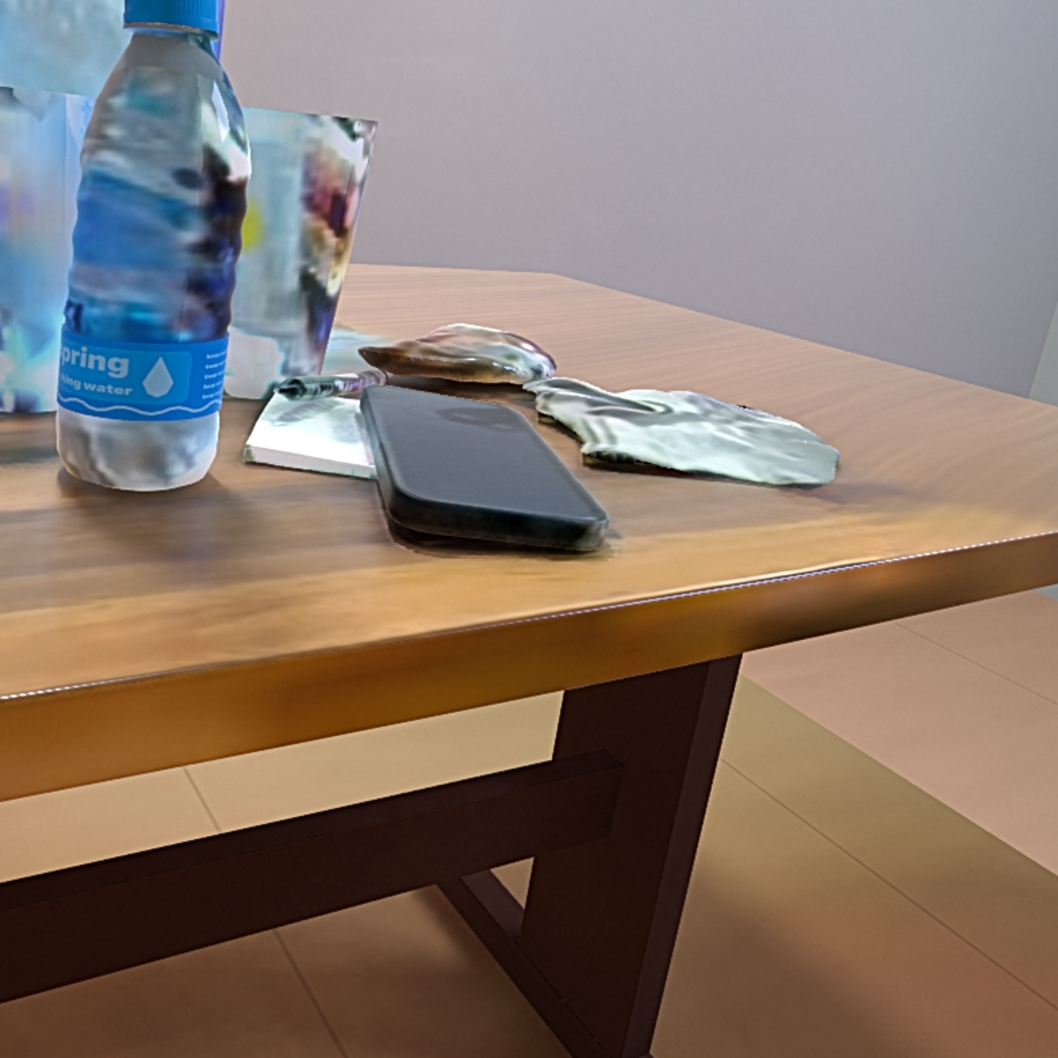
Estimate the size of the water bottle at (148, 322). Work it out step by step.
Actual size ≈ 15.9 cm
Edge pixels: (130, 489), (180, 26)
Apparent size = √((180 - 130)² + (489 - 26)²) = 466 px
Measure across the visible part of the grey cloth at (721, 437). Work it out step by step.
Actual size ≈ 15.2 cm
Edge pixels: (537, 409), (840, 456)
Apparent size = √((840 - 537)² + (456 - 409)²) = 307 px
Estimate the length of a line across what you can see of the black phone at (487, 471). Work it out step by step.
Actual size ≈ 8.5 cm
Edge pixels: (370, 452), (585, 488)
Apparent size = √((585 - 370)² + (488 - 452)²) = 218 px
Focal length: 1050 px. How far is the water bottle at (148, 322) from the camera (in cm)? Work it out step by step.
Depth = focal length · actual size / apparent size = 1050 · 15.9 / 466 = 35.8 cm
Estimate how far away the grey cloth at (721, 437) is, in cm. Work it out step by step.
Depth = focal length · actual size / apparent size = 1050 · 15.2 / 307 = 52.0 cm
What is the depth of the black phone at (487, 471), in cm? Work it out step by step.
Depth = focal length · actual size / apparent size = 1050 · 8.5 / 218 = 40.9 cm
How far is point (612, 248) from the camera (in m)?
1.808
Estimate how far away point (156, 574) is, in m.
0.314
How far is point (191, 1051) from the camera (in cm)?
102.7
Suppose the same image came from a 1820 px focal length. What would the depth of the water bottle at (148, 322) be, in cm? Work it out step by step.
Depth = focal length · actual size / apparent size = 1820 · 15.9 / 466 = 62.1 cm
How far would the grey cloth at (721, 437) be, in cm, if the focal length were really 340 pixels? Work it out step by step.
Depth = focal length · actual size / apparent size = 340 · 15.2 / 307 = 16.8 cm
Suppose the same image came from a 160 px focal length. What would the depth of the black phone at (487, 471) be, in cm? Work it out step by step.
Depth = focal length · actual size / apparent size = 160 · 8.5 / 218 = 6.2 cm
